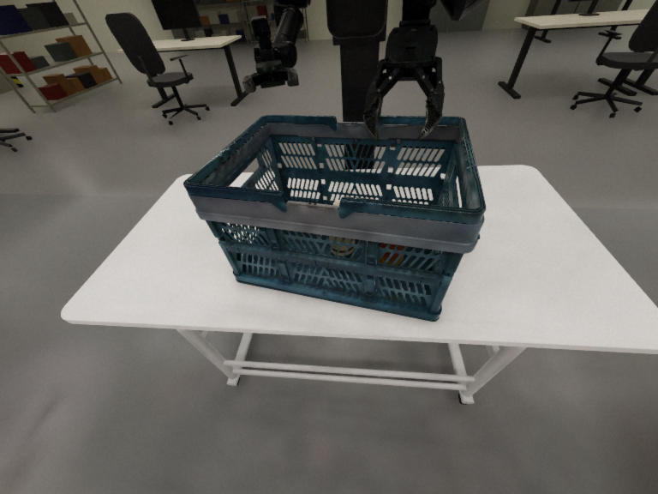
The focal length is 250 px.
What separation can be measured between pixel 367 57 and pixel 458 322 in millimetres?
1014

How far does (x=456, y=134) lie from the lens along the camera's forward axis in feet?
1.640

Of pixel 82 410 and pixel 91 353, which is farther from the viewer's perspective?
pixel 91 353

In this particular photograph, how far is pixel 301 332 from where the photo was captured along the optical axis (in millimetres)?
481

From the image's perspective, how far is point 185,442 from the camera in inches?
39.49

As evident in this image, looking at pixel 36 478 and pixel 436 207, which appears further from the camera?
pixel 36 478

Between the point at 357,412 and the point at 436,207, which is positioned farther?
the point at 357,412

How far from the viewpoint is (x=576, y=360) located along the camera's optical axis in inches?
44.01

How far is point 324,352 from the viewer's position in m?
1.211

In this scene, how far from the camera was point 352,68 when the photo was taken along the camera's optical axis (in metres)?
1.010

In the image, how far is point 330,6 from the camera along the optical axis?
75.2 cm

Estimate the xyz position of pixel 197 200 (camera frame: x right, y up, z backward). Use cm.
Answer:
(-21.1, 7.5, -40.7)

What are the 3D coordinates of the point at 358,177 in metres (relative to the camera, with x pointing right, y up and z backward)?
(0.073, 0.170, -0.627)

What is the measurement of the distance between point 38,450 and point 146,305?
3.713 feet

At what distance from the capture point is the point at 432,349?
3.900 feet

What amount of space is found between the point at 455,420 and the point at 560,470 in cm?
34.3

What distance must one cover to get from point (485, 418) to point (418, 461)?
1.044ft

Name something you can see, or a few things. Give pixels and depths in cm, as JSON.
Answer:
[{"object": "dark teal basket", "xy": [294, 223], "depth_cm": 38.3}]
